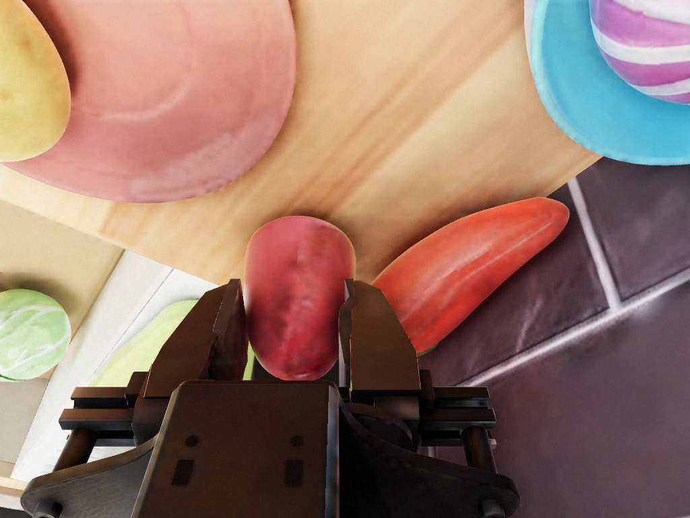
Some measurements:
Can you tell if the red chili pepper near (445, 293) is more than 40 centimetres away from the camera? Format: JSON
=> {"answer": false}
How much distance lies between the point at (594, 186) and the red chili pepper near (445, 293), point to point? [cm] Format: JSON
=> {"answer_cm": 5.1}
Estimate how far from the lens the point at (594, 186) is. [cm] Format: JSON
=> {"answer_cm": 15.1}
